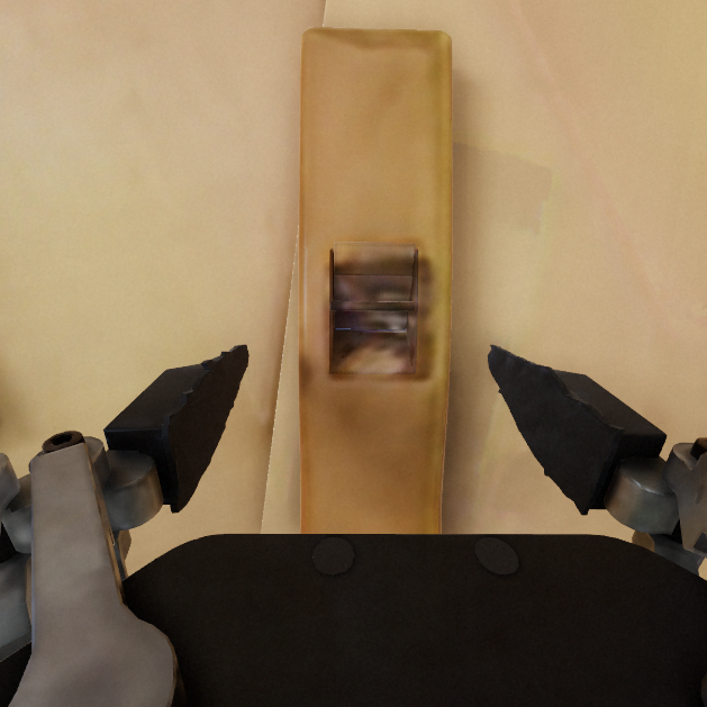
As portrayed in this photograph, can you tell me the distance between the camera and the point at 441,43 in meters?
0.13

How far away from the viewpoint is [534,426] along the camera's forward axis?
95mm

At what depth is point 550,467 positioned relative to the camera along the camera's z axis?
3.42 inches

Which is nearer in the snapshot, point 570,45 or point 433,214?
point 433,214

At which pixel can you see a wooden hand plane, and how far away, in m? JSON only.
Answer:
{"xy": [351, 481], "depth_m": 0.133}

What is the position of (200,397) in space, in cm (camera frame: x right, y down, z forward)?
(-3.5, 1.0, 8.2)

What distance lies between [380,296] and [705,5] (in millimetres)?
189

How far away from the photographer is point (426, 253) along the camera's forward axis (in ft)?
0.42

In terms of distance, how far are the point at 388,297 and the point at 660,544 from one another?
0.325ft

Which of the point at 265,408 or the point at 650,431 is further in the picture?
the point at 265,408

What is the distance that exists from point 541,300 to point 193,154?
0.566 feet

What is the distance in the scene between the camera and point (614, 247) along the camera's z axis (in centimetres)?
15.7

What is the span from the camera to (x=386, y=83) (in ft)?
0.42

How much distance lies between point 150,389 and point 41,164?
0.16m

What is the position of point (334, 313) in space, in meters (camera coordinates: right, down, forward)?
(-0.008, -0.016, 0.139)

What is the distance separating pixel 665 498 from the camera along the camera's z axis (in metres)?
0.06

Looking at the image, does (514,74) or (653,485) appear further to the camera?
(514,74)

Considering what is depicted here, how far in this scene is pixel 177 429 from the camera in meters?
0.07
